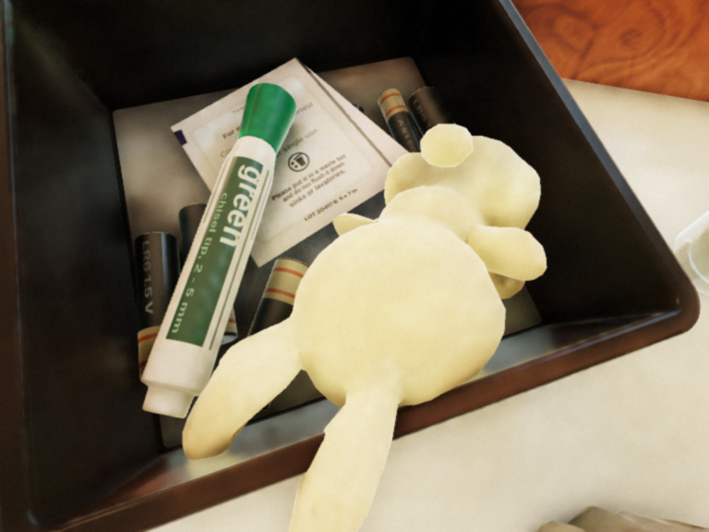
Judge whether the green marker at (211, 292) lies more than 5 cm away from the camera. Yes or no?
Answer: yes
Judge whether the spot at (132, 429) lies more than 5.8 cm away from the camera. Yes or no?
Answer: yes
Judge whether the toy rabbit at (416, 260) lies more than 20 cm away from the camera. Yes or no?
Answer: no
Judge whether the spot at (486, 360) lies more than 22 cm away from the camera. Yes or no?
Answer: no
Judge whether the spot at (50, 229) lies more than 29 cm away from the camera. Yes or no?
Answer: no
